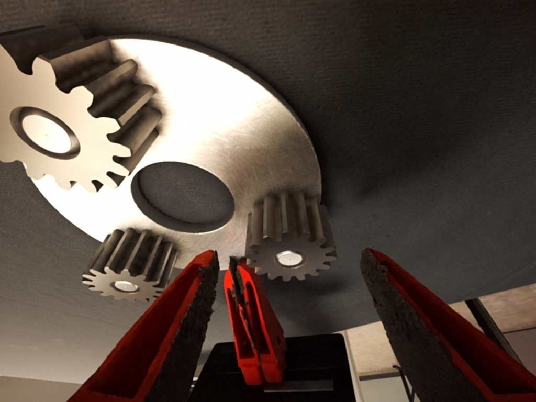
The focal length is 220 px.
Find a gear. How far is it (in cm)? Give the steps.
Location: (281, 216)
Edge pixels: (245, 246), (330, 225)
Size in the image = sqrt((330 - 245)^2 + (246 - 225)^2) = 88 px
True size ≈ 4.1 cm
Distance = focal length * true size / size in the image = 220 * 4.1 / 88 = 10.2 cm
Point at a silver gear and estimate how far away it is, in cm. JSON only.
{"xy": [137, 261], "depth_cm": 12.1}
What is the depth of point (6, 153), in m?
0.064
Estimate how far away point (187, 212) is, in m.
0.131
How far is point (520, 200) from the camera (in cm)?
12.4
